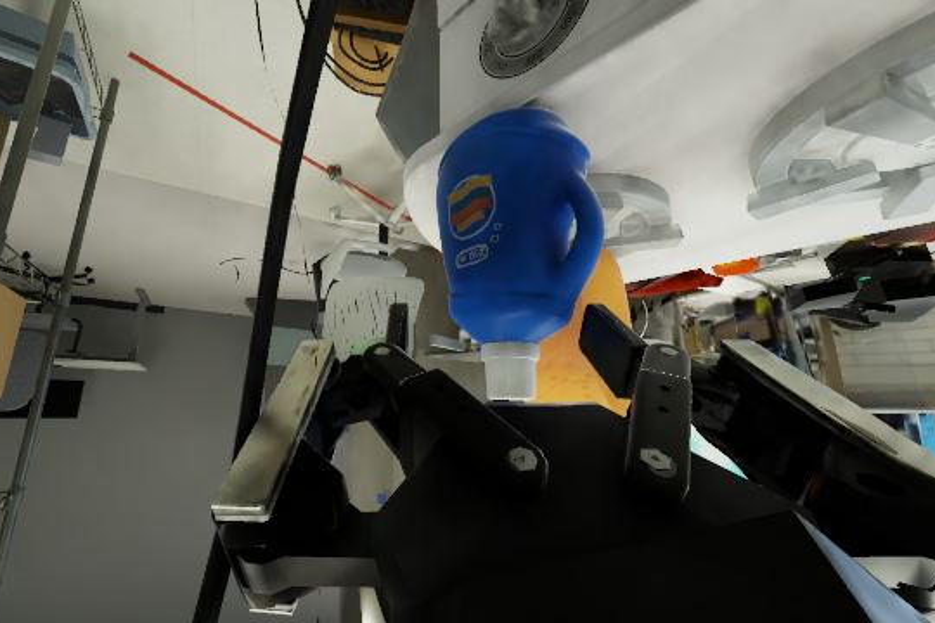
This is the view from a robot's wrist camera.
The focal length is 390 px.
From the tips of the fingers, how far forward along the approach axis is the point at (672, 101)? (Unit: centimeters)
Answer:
3.6 cm
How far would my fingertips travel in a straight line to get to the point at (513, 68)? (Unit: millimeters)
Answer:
119 mm
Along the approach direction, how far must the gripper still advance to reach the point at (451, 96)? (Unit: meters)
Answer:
0.090 m
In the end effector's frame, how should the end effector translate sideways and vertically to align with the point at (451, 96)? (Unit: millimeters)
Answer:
Left: 15 mm, up: 91 mm
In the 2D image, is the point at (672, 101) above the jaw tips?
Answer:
Yes
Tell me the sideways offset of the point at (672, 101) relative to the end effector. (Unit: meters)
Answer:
Right: 0.077 m
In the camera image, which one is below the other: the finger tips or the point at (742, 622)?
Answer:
The point at (742, 622)
